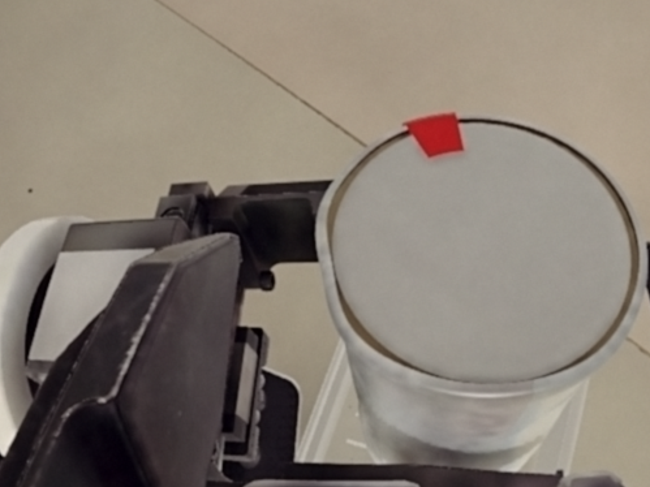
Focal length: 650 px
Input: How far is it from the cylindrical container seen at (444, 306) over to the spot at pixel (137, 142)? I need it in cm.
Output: 31.9 centimeters
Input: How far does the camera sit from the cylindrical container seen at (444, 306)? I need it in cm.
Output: 9.1 centimeters
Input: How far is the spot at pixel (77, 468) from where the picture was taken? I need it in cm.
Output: 5.9 centimeters
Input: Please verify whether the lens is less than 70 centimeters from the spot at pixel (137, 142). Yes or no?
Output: yes
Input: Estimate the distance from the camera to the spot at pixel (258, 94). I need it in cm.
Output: 38.1 centimeters
